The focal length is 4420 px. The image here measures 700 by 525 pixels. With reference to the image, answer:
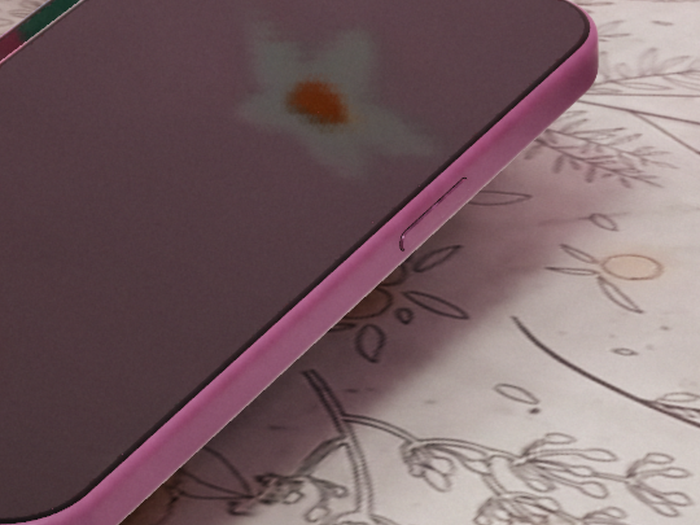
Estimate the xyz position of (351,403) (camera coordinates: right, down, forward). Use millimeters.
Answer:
(0, 19, 599)

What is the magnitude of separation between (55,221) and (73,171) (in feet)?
0.041

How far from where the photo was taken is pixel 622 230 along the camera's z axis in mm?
646

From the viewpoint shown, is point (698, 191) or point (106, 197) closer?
point (106, 197)

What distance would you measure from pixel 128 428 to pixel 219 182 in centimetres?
5.8

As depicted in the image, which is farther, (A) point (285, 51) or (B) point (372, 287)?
(A) point (285, 51)

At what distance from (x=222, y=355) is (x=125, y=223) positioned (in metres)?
0.035

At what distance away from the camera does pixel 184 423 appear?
54.5cm

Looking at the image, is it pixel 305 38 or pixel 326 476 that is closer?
pixel 326 476

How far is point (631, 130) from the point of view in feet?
2.219

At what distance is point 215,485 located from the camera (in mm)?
579

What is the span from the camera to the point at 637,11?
716mm

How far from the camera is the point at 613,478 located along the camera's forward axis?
1.910 ft

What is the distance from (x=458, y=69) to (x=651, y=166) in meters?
0.061

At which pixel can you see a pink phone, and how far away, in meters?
[108,249], 0.577 meters

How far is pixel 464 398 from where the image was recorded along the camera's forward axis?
1.972 ft

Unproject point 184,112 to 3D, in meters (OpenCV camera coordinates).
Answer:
(-0.023, -0.021, 0.606)

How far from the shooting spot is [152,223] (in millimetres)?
582
